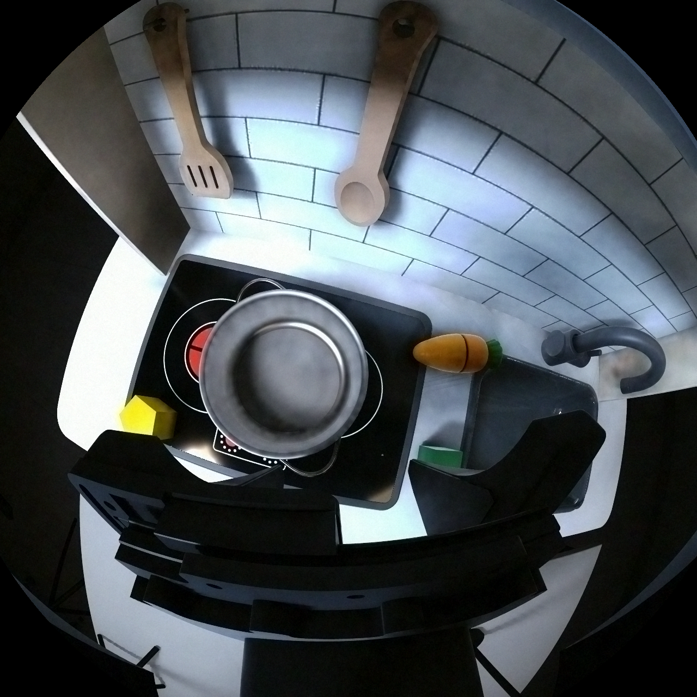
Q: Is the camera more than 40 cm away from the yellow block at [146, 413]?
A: no
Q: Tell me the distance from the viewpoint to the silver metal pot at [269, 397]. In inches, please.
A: I'd estimate 9.2 in.
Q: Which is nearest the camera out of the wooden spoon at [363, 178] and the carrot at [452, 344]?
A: Should be the wooden spoon.
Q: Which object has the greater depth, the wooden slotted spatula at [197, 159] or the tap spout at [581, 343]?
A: That would be the tap spout.
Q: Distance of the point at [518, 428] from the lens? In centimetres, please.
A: Somewhere near 32.3 cm.
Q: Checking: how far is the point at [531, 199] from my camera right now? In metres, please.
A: It's roughly 0.138 m from the lens.
